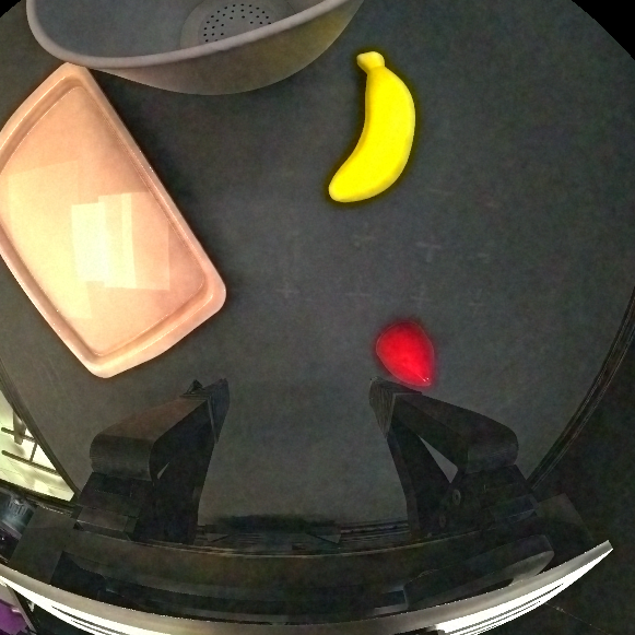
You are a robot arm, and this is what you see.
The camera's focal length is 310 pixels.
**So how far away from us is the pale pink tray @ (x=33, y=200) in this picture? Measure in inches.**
5.8

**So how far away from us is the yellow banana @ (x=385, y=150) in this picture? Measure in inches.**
5.7

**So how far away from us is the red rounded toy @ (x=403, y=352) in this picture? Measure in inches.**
8.0

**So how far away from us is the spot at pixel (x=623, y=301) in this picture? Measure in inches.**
9.5

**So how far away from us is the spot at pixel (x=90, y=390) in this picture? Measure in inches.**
9.1

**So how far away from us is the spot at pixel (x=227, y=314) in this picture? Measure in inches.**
8.4

